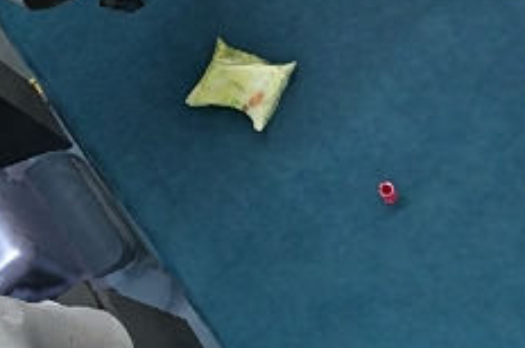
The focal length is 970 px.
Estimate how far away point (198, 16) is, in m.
1.250
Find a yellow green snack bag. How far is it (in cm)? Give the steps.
Position in the image: (241, 84)
Endpoints: (206, 70), (280, 97)
Size in pixels = sqrt((280 - 206)^2 + (97 - 70)^2) = 79 px
True size: about 9.9 cm
Depth = focal length * true size / size in pixels = 970 * 9.9 / 79 = 121.6 cm
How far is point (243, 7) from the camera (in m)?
1.232
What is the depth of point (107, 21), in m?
1.292
